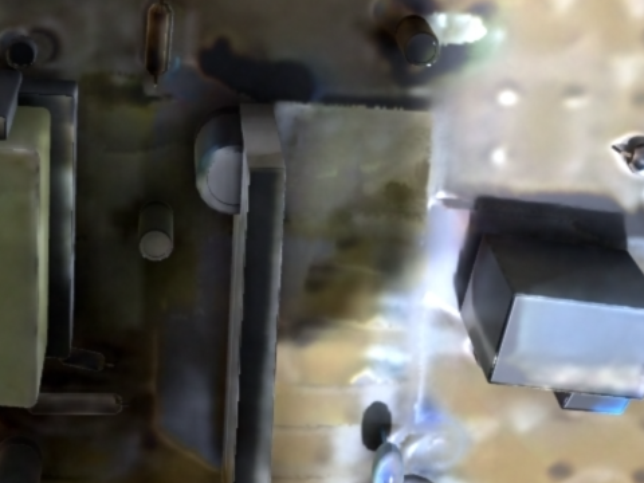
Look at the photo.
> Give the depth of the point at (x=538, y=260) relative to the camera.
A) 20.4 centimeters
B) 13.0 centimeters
A
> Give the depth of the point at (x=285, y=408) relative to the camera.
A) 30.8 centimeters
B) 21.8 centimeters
B
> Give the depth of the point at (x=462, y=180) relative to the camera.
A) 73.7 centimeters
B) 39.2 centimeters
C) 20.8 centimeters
C
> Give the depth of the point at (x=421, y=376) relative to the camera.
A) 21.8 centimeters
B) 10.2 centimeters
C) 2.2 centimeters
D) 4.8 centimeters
A
